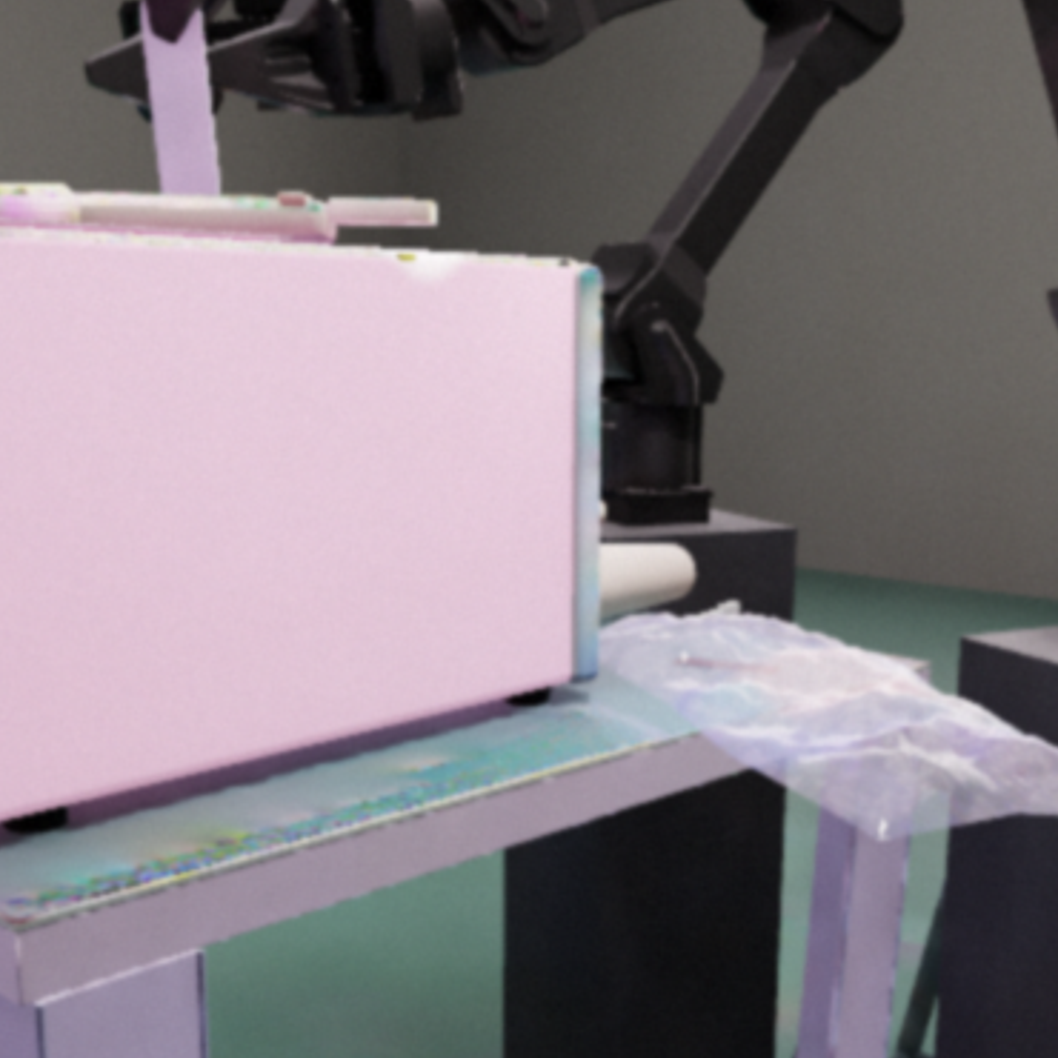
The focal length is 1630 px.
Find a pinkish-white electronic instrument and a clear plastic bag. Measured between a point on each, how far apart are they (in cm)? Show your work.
Pinkish-white electronic instrument: at (396, 430), depth ≈ 48.5 cm
Clear plastic bag: at (867, 759), depth ≈ 46.3 cm
Gap across the image ≈ 16.8 cm
Depth gap = 48.5 - 46.3 = 2.2 cm
Straight-line distance = sqrt(gap across the image^2 + depth gap^2) = sqrt(16.8^2 + 2.2^2) = 16.9 cm
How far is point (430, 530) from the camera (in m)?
0.502
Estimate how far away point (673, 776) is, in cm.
53.0
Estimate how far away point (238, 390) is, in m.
0.438
